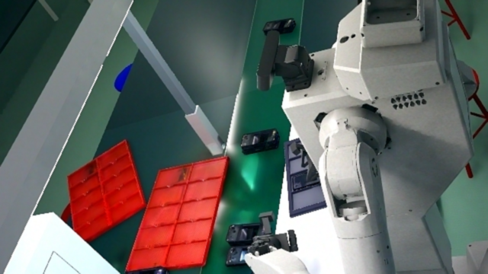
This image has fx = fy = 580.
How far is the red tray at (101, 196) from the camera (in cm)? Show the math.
Actual span ~ 36.4 cm
Edges: (71, 213), (137, 172)
Span in pixels = sqrt((137 - 71)**2 + (213 - 172)**2) = 78 px
Distance = focal length * actual span / span in pixels = 580 * 36.4 / 78 = 270.7 cm
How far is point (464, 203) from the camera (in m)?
2.705
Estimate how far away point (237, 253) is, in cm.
208.2
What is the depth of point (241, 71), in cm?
291.2
